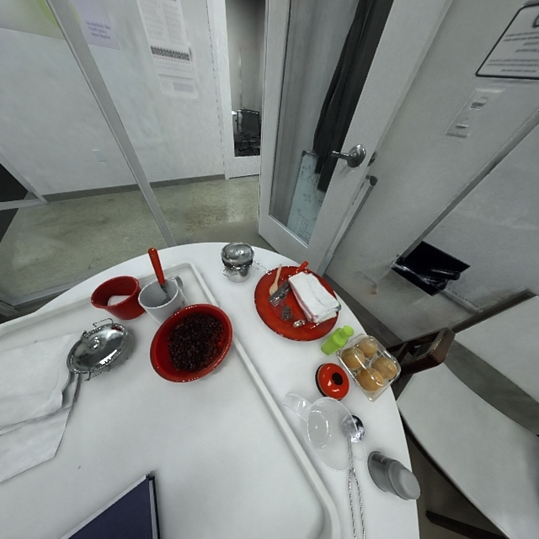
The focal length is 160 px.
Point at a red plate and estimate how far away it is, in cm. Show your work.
Location: (264, 312)
Edge pixels: (256, 285), (325, 335)
Size in the image = sqrt((325 - 256)^2 + (335 - 285)^2) = 85 px
True size ≈ 23.8 cm
Depth = focal length * true size / size in the image = 160 * 23.8 / 85 = 44.8 cm
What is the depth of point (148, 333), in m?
0.393
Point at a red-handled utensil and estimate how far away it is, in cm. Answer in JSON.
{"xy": [152, 253], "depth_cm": 35.0}
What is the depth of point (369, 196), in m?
0.933
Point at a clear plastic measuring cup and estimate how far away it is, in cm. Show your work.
Location: (339, 440)
Edge pixels: (304, 439), (349, 411)
Size in the image = sqrt((349 - 304)^2 + (439 - 411)^2) = 53 px
True size ≈ 8.9 cm
Depth = focal length * true size / size in the image = 160 * 8.9 / 53 = 26.9 cm
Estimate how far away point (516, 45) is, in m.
0.466
